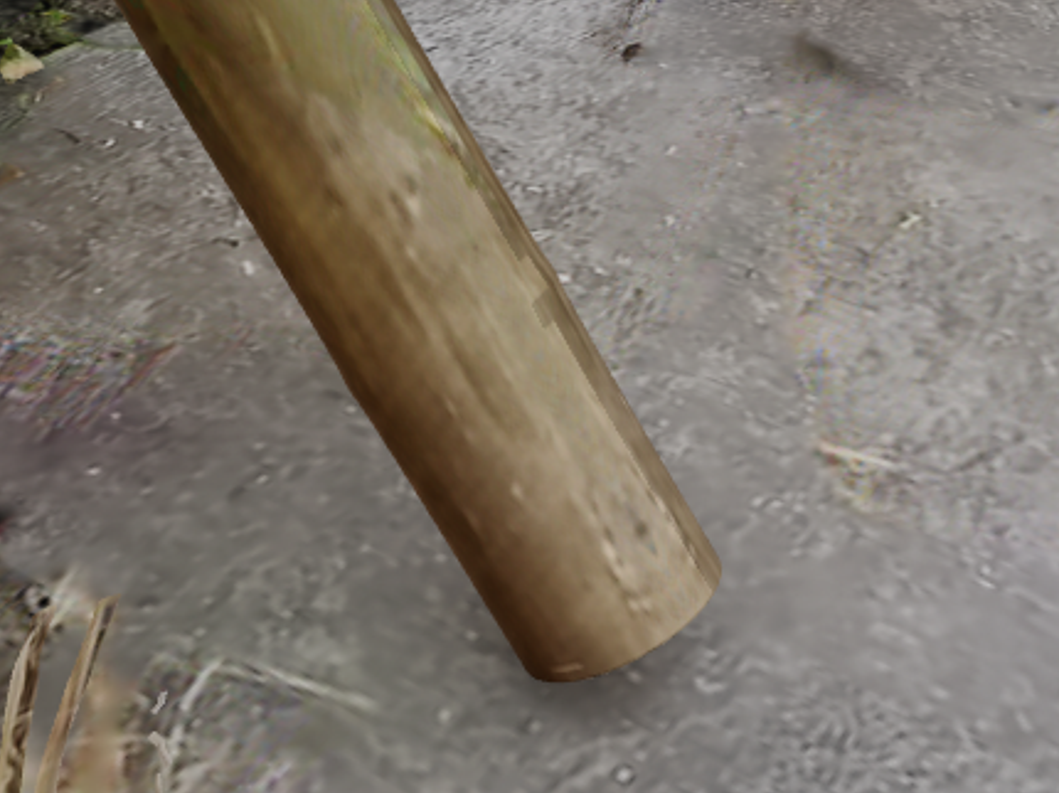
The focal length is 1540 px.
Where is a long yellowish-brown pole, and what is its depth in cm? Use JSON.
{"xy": [353, 102], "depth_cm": 51.2}
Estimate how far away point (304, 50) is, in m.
0.507
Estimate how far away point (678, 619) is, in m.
0.552
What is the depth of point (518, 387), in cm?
53.1
